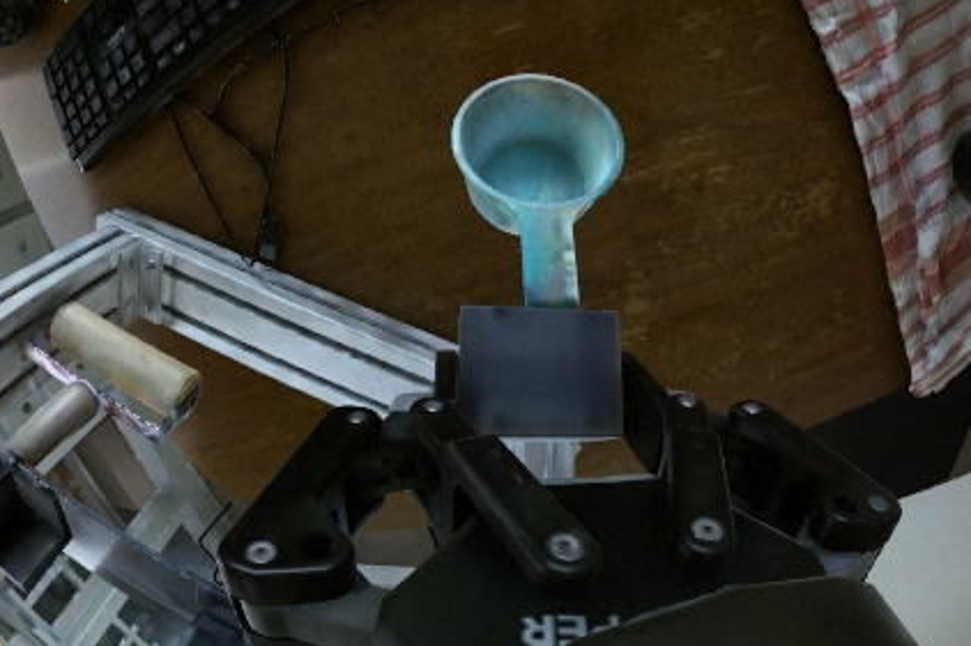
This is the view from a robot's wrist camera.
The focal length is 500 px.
**Tell me the gap between the fingertips and the black keyboard at pixel [162, 5]. Use centimeters. A rough figure will do.**
Approx. 38 cm.

